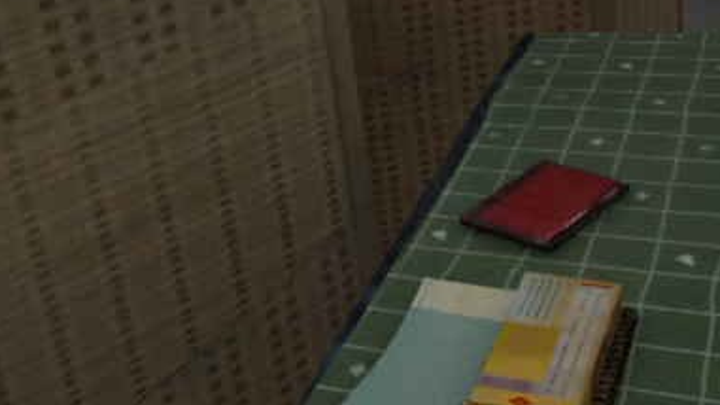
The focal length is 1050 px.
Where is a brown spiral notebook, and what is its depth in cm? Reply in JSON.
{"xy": [609, 369], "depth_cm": 68.6}
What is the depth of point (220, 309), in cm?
91.0
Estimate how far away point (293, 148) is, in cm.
93.6
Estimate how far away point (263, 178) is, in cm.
91.7
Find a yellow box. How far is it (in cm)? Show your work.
Position in the image: (560, 341)
Endpoints: (497, 338), (602, 373)
Size in pixels = sqrt((602 - 497)^2 + (373 - 338)^2) = 111 px
Real size ≈ 6.9 cm
Depth = focal length * real size / size in pixels = 1050 * 6.9 / 111 = 65.3 cm
